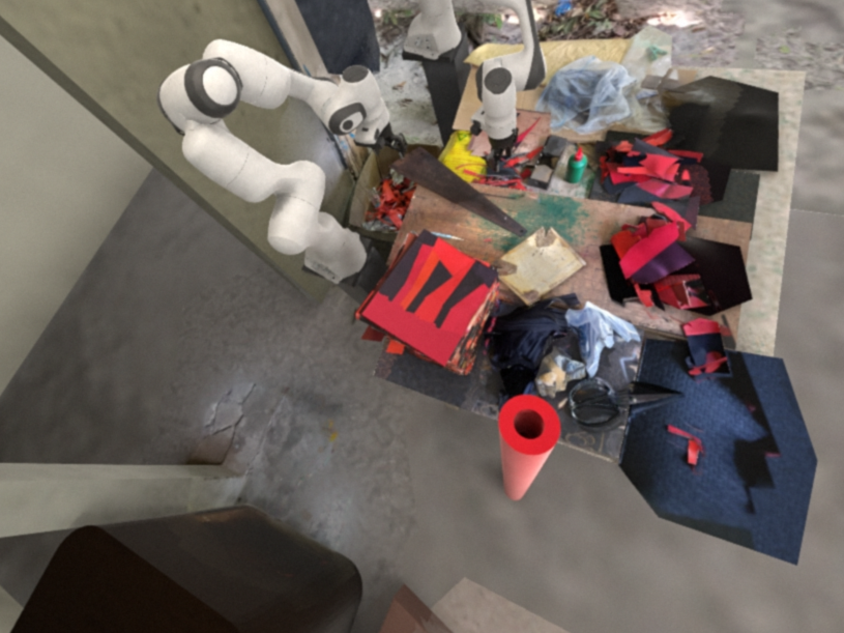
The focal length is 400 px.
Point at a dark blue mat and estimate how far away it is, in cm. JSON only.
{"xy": [757, 514], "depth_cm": 87.1}
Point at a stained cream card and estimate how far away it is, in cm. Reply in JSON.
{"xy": [547, 259], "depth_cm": 116.8}
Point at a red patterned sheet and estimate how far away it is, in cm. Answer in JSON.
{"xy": [448, 303], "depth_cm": 96.2}
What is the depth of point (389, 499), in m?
1.805
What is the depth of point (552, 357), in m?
1.059
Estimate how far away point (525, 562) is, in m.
1.588
